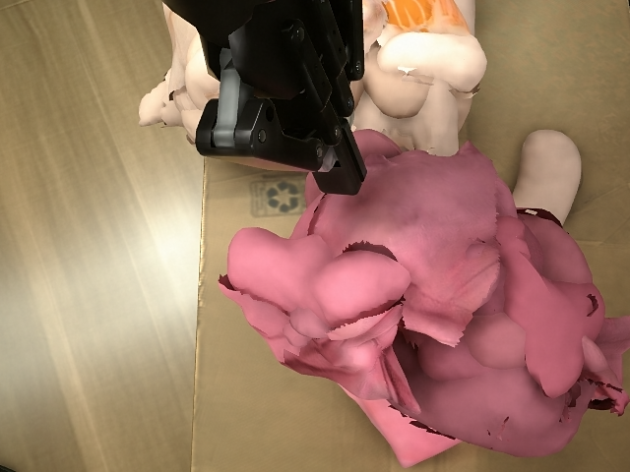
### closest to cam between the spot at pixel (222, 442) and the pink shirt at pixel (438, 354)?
pink shirt at pixel (438, 354)

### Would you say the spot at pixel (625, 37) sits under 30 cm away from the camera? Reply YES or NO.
NO

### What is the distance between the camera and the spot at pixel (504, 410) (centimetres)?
38.4

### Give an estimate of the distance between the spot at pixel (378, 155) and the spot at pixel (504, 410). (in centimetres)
14.6

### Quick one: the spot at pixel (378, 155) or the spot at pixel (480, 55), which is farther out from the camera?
spot at pixel (480, 55)

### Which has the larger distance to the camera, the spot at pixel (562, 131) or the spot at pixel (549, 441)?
spot at pixel (562, 131)

